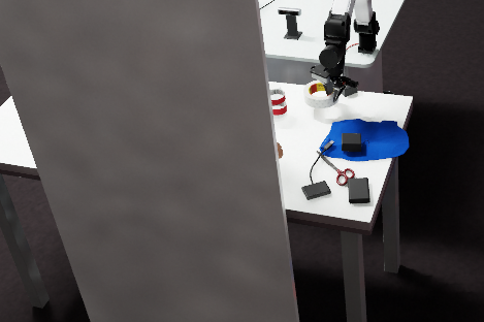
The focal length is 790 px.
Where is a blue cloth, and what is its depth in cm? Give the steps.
Pixel: (384, 143)
Endpoints: (323, 140), (408, 140)
Apparent span = 408 - 323 = 85 px
Physical span ≈ 25.8 cm
Distance = focal length * physical span / apparent span = 790 * 25.8 / 85 = 239.8 cm
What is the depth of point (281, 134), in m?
2.467
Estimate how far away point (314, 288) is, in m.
2.909
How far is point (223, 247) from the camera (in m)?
2.335
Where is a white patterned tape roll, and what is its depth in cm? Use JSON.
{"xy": [315, 84], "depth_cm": 254.6}
